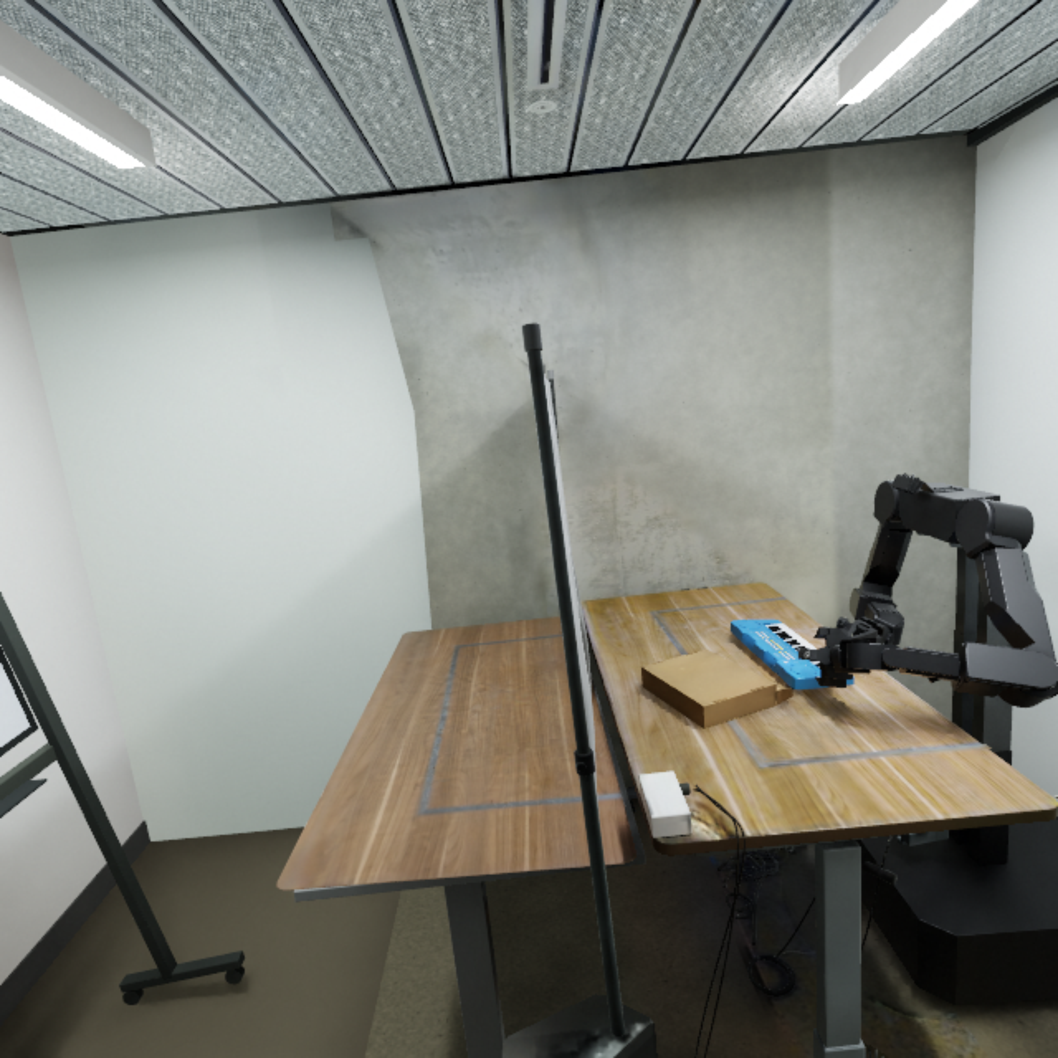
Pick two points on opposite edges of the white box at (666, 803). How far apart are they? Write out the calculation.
Actual size: about 7.7 cm
Endpoints: (644, 810), (684, 799)
Size in the image = sqrt((684 - 644)^2 + (810 - 799)^2) = 41 px
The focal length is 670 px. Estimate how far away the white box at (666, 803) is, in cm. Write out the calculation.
Depth = focal length * actual size / size in the image = 670 * 7.7 / 41 = 125.8 cm
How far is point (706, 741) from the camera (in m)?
1.520
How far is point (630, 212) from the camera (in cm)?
239.2
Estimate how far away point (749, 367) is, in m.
2.499
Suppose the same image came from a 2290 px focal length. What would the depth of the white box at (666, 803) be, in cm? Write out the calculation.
Depth = focal length * actual size / size in the image = 2290 * 7.7 / 41 = 430.1 cm
